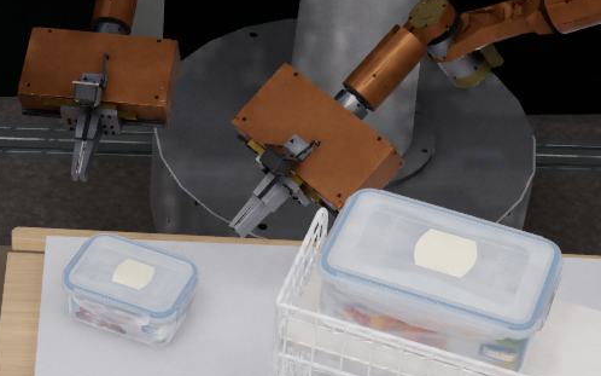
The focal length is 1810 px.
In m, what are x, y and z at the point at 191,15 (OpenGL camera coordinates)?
(-0.178, 0.281, -2.945)

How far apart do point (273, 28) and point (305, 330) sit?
121.2 centimetres

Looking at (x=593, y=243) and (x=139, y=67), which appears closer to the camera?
(x=139, y=67)

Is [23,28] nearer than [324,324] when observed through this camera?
No

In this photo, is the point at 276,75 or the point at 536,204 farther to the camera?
the point at 536,204

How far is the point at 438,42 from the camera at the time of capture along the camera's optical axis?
5.997ft

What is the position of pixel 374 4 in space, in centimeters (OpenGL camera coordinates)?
(9.4, 23.3, -229.6)

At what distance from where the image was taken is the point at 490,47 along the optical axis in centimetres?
184.9

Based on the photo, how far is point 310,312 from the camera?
1.508m

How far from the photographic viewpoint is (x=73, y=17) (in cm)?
297.0

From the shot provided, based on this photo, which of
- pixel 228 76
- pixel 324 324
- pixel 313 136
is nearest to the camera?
pixel 324 324

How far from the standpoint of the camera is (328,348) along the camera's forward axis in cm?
154.6

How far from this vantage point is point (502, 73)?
3.057 m

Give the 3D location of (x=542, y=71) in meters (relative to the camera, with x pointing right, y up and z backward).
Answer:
(0.410, 0.196, -3.073)

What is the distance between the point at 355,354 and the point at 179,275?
0.332 meters

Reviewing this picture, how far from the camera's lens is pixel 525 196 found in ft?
8.153

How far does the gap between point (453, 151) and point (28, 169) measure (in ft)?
2.520

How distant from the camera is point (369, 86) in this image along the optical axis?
1801 mm

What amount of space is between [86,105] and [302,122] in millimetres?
225

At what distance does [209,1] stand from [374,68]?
1.151 metres

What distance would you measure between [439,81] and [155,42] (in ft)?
2.741

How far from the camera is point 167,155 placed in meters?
2.462

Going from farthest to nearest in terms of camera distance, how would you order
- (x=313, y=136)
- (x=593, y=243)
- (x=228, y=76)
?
(x=593, y=243)
(x=228, y=76)
(x=313, y=136)
